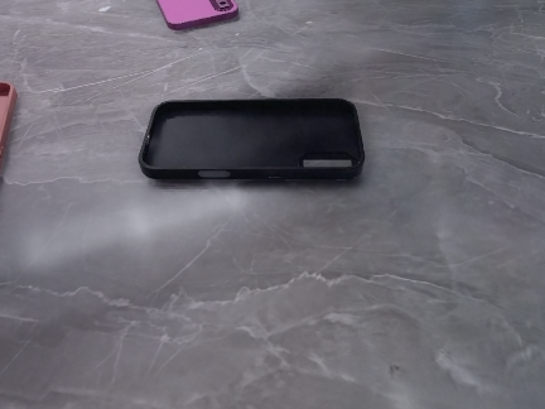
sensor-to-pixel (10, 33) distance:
45 cm
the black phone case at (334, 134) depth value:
34 cm
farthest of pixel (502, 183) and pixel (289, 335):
pixel (502, 183)
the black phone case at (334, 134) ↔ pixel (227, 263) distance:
13 cm
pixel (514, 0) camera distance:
46 cm
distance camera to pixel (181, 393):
24 cm
